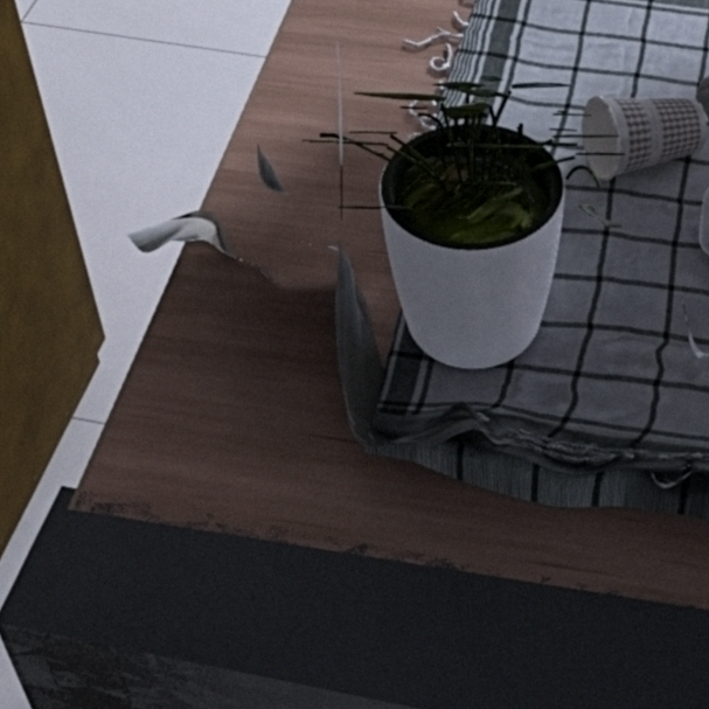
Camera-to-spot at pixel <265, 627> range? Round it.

~4 ft

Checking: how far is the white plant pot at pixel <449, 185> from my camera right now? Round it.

~4 ft

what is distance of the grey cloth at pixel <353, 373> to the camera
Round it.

~4 ft

